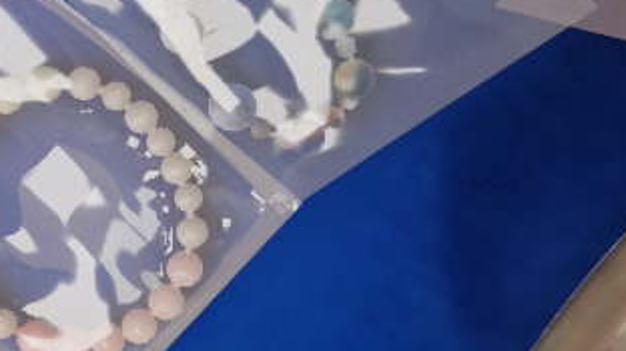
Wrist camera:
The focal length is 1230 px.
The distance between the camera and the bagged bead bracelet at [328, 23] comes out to 255 millimetres.
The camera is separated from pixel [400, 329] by 283 millimetres.
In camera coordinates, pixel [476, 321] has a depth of 284 millimetres.
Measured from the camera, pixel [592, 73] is 270 millimetres away.
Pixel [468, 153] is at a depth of 273 millimetres.
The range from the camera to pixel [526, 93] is 271 millimetres.
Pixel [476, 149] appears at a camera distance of 273 millimetres.
